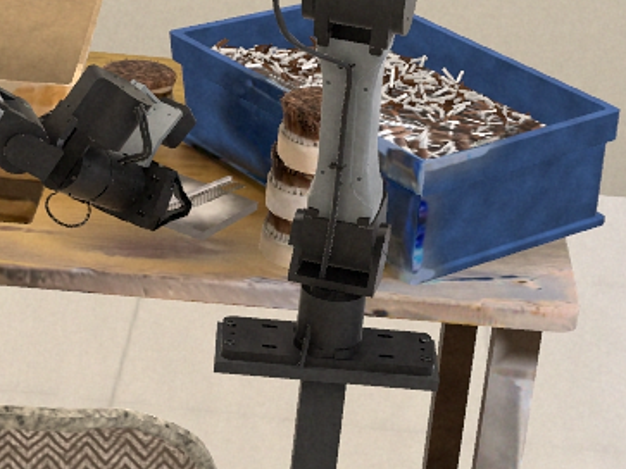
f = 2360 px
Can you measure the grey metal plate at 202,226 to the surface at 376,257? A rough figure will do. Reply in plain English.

I'd say 0.3 meters.

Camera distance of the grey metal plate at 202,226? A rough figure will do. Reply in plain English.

Looks like 2.5 meters.

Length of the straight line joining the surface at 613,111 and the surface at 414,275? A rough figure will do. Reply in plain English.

That's roughly 0.3 meters.

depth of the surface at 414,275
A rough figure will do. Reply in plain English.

It's about 2.4 meters away.

